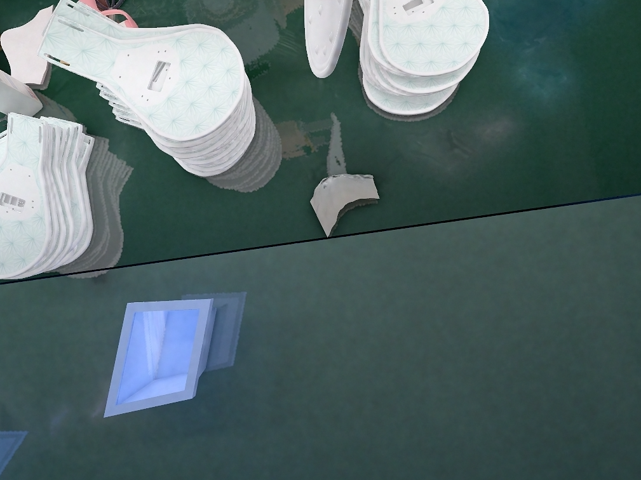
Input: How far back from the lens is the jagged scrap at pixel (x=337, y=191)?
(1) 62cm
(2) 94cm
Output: (1)
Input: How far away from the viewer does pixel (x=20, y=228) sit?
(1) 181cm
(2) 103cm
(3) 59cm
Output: (3)
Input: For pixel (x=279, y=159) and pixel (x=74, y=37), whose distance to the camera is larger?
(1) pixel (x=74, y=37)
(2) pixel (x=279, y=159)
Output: (2)
